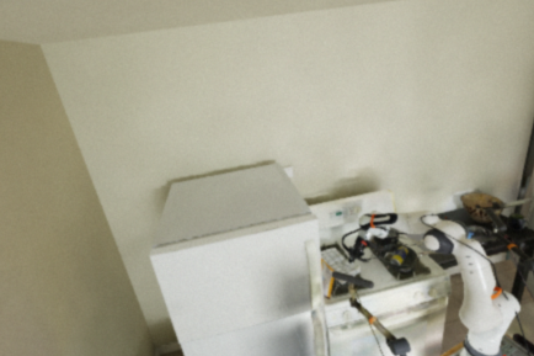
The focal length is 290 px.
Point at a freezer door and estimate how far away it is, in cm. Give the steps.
Position in the image: (197, 282)
Edges: (162, 296), (320, 259)
Size in the image = sqrt((320 - 162)^2 + (296 - 259)^2) = 162 px
Physical size ≈ 70.0 cm
Distance = focal length * physical size / size in the image = 290 * 70.0 / 162 = 125.3 cm
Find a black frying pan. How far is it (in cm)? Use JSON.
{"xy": [412, 256], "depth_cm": 175.3}
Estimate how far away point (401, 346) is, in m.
1.013
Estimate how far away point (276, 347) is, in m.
1.454
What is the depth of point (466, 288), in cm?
121.0
